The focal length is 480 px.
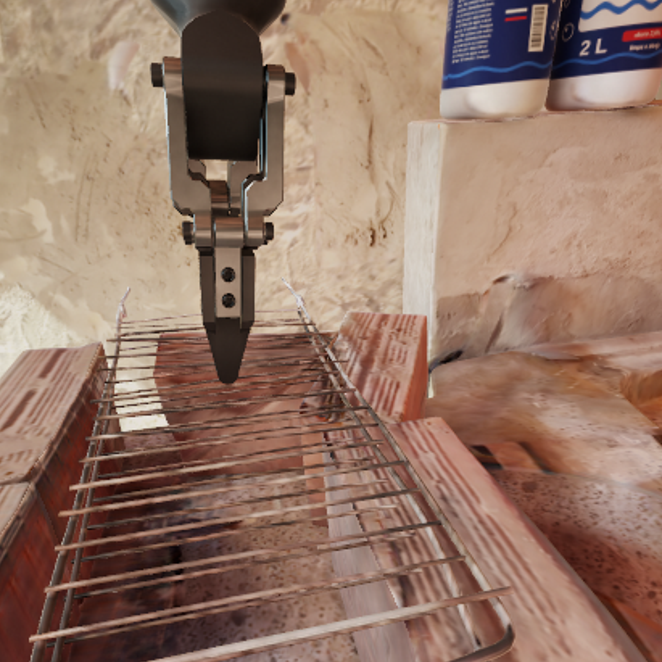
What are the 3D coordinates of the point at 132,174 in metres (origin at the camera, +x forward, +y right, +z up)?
(1.000, -0.418, 0.320)

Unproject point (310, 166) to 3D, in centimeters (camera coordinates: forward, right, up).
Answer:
(105.3, -5.1, 34.3)

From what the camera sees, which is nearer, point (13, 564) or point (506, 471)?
point (13, 564)

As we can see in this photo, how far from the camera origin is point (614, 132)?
0.550 metres

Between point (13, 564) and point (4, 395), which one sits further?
point (4, 395)

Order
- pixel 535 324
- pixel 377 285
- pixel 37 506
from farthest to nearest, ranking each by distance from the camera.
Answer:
pixel 377 285 > pixel 535 324 > pixel 37 506

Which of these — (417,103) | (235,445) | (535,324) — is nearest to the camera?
(235,445)

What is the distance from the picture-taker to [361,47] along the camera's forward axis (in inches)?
38.75

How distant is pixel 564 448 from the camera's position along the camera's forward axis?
18.32 inches

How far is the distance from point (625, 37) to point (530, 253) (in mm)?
210

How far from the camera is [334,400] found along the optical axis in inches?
13.88

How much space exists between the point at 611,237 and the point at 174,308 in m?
0.875

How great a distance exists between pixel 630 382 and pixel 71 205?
3.437 feet

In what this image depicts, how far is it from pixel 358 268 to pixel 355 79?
0.381 metres

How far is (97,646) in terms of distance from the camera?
29.2 cm

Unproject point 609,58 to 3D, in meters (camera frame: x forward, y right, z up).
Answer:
(0.514, 0.266, 0.259)

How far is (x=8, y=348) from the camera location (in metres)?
1.100

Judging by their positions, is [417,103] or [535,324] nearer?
[535,324]

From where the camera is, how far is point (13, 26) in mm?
878

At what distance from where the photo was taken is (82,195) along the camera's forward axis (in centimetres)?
99.9

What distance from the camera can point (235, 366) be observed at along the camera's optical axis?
202mm

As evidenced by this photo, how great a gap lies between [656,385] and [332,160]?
0.729 meters

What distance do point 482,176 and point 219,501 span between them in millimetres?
428
